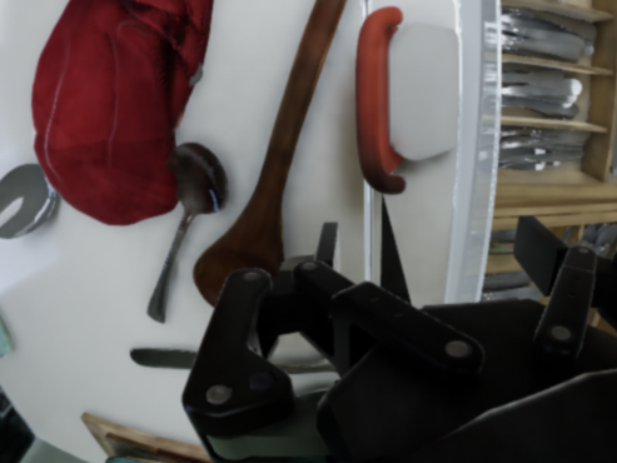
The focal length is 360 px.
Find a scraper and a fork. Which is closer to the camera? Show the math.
Scraper: at (422, 117), depth ≈ 17.1 cm
Fork: at (550, 95), depth ≈ 36.7 cm
Comparison: 17.1 < 36.7
Answer: scraper
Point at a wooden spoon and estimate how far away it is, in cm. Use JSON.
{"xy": [240, 245], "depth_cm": 21.2}
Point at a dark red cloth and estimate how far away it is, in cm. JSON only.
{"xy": [101, 68], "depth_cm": 17.8}
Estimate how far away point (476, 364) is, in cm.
6.3
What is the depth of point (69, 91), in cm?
17.2
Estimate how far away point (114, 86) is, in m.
0.180
